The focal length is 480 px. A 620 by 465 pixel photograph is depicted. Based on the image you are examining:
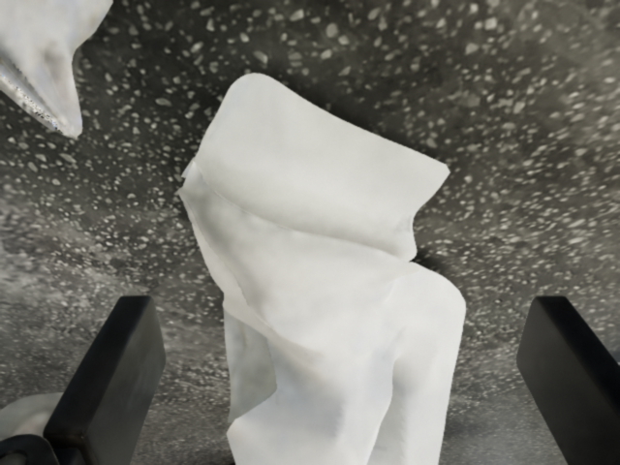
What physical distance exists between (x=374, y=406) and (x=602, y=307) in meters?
0.121

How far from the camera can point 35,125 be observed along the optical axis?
0.431 ft

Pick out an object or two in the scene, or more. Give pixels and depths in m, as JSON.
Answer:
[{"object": "crumpled white paper", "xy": [377, 340], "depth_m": 0.162}]

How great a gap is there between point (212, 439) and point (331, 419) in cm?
23.5

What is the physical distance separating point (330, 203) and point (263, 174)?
0.070ft

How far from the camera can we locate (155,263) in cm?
18.1

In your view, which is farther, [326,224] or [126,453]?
[326,224]

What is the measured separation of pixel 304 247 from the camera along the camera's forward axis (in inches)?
4.57

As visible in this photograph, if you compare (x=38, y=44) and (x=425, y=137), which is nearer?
(x=38, y=44)

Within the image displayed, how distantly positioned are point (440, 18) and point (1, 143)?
123mm

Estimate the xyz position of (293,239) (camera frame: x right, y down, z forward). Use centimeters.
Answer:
(-0.4, 0.2, 11.3)

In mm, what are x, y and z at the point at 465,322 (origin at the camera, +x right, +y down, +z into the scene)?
(71, 41, 219)

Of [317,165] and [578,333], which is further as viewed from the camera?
[317,165]

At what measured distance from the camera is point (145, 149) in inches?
5.45

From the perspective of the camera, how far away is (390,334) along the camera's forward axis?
0.170 meters

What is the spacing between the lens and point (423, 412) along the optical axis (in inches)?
7.12

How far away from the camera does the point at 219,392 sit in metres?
0.283

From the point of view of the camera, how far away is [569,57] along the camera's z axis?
0.117 m
